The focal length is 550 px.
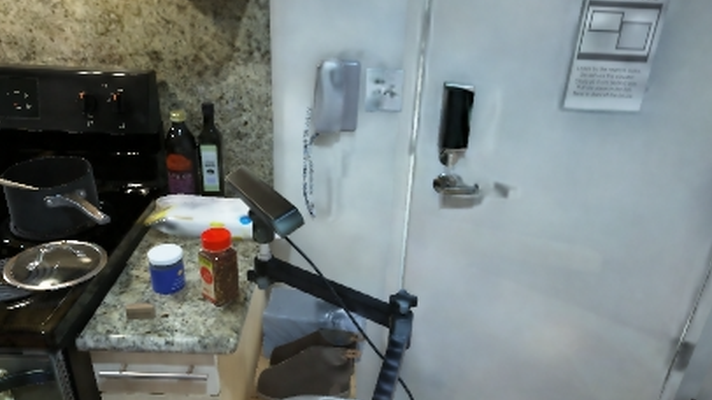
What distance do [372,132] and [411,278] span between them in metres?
0.480

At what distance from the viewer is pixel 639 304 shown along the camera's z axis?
1.713 meters

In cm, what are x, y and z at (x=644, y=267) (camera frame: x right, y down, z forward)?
(87.6, 20.5, 165.2)

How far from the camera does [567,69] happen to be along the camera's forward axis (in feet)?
4.546

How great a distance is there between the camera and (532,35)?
4.428ft

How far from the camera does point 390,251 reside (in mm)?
1636

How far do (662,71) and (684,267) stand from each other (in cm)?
63.5

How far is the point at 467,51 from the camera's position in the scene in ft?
4.486

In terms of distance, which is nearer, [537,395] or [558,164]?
[558,164]

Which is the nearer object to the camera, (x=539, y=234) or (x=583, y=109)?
(x=583, y=109)

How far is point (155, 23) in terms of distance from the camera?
133.5 cm

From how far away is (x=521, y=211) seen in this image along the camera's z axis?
1.567 meters

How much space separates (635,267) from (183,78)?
140.7 centimetres

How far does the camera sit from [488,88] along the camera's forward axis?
4.621ft

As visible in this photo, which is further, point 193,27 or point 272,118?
point 272,118

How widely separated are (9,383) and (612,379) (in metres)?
1.753

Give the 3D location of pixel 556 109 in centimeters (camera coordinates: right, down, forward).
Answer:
(52.7, -23.7, 143.3)

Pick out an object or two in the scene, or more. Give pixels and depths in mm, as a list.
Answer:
- glass lid (92, 258): 1089 mm
- oven (32, 386): 961 mm
- dark grey pot (76, 186): 1173 mm
- blue jar (167, 274): 1096 mm
- dark bottle (214, 155): 1404 mm
